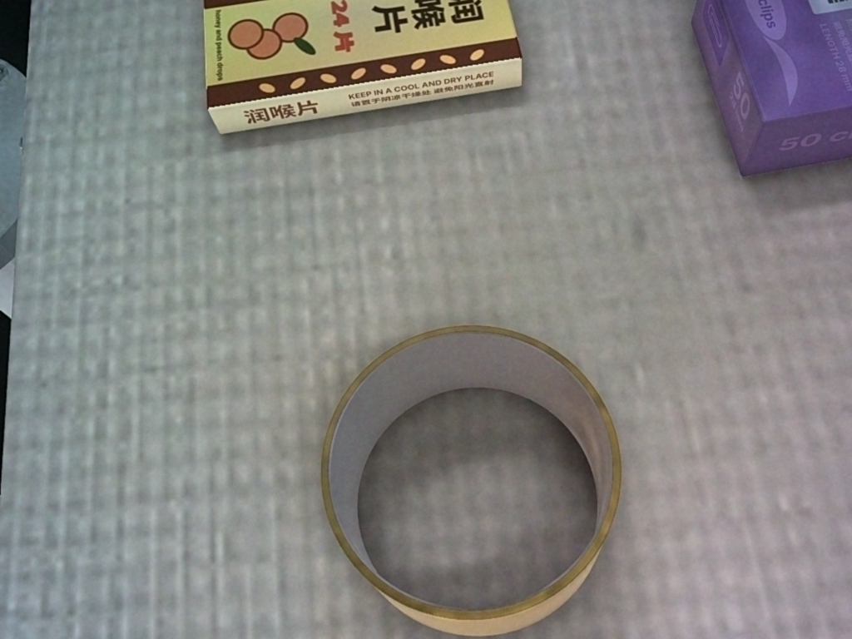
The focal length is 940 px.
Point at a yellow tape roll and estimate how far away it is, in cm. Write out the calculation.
Location: (568, 391)
Edges: (366, 367), (581, 583)
Apparent size = √((581 - 366)² + (583 - 367)²) = 305 px
Real size ≈ 8.7 cm
Depth = focal length × real size / apparent size = 940 × 8.7 / 305 = 26.8 cm
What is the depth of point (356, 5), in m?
0.381
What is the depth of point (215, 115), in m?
0.372
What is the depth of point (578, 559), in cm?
25.7
